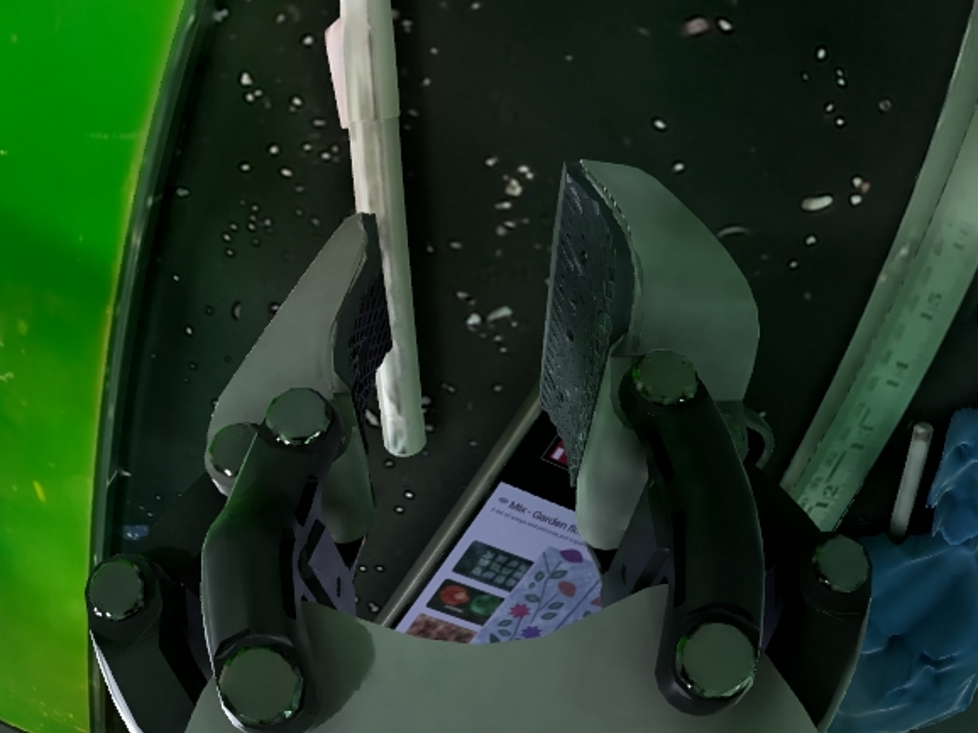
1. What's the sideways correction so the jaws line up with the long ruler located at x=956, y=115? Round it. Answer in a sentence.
The left/right displacement of the long ruler located at x=956, y=115 relative to the tool tip is 0.15 m to the right.
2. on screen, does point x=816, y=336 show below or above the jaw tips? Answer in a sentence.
Point x=816, y=336 appears below the jaw tips in the photo.
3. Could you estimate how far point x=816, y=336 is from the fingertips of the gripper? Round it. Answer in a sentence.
The distance from the fingertips to point x=816, y=336 is 0.13 m.
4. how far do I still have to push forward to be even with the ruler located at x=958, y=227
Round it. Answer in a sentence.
Along the tool axis, the ruler located at x=958, y=227 sits beyond the tool tip by 0.04 m.
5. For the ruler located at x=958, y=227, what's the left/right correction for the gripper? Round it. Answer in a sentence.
The left/right displacement of the ruler located at x=958, y=227 relative to the tool tip is 0.15 m to the right.
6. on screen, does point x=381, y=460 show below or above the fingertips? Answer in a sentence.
In the picture, point x=381, y=460 is below the fingertips.
